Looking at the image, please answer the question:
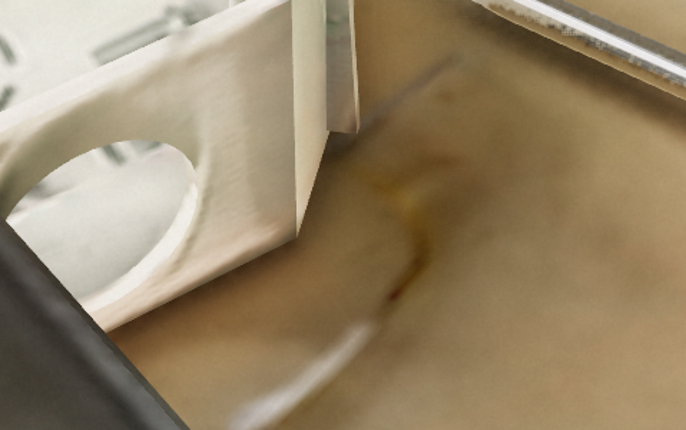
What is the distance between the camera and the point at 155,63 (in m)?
0.229

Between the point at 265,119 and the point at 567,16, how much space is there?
1.70 inches

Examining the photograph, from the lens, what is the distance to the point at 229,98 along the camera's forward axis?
0.782 ft

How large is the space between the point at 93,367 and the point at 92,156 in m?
0.079

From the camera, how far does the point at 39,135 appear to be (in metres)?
0.227

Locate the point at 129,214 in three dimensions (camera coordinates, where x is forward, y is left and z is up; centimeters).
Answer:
(26.2, 2.3, 0.0)

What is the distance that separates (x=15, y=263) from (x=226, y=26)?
4.2 centimetres

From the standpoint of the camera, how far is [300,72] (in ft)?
0.805

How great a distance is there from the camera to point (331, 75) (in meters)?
0.262

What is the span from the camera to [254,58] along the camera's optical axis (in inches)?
9.31

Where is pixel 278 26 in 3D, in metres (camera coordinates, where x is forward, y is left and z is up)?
(0.235, 0.006, 0.018)

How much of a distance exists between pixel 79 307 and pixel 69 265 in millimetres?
62

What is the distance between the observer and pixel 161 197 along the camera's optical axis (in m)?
0.263

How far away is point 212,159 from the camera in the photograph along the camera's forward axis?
24.3 centimetres

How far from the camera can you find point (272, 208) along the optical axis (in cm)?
25.5

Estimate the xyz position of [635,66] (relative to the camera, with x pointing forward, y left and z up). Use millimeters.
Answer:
(265, -32, 16)

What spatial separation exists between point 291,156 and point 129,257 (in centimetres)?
2.1
